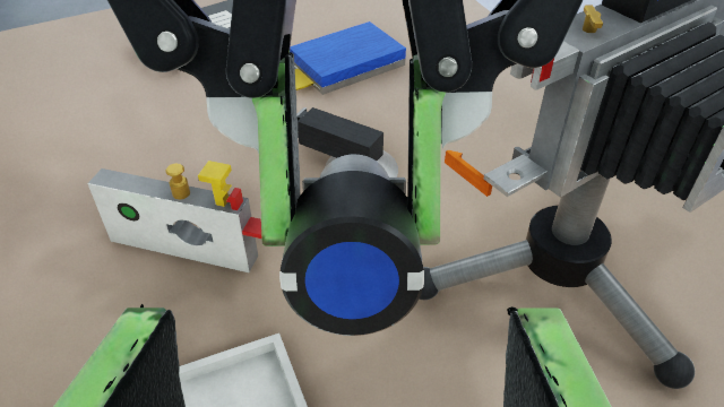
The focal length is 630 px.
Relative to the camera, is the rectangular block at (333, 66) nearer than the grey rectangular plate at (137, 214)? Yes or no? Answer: no
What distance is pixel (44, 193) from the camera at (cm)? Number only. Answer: 47.6
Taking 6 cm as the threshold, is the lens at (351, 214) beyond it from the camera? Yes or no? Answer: yes
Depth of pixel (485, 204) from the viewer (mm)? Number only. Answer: 467
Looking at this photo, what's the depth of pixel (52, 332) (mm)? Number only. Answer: 385
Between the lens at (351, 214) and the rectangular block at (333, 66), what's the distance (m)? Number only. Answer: 0.446
